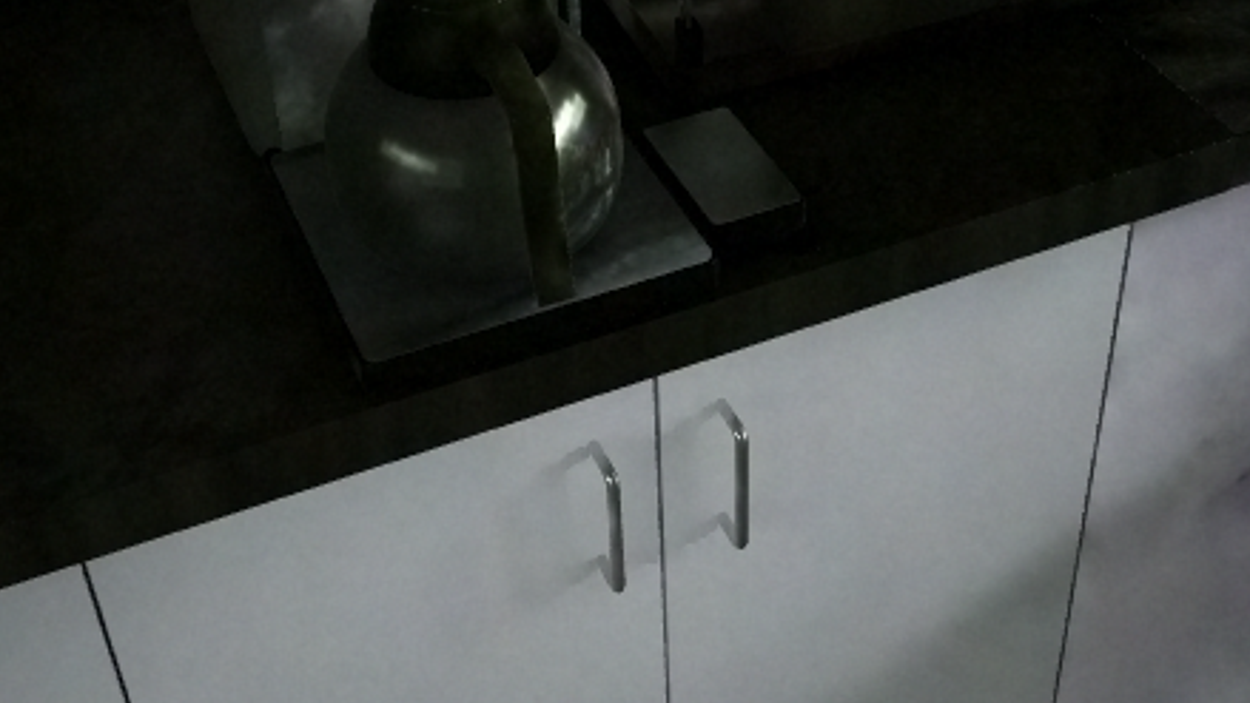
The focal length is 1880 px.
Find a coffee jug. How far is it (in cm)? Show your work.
Location: (499, 192)
Edge pixels: (344, 62), (620, 170)
Size in the image = √((620 - 344)² + (170 - 62)²) = 296 px
Real size ≈ 16.7 cm
Distance from the camera = focal length · real size / size in the image = 1880 · 16.7 / 296 = 106.1 cm
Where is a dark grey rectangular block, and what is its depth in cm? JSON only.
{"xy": [721, 189], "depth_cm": 112.2}
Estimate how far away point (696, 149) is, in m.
1.16
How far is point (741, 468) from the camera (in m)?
1.14
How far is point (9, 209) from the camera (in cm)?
117.0
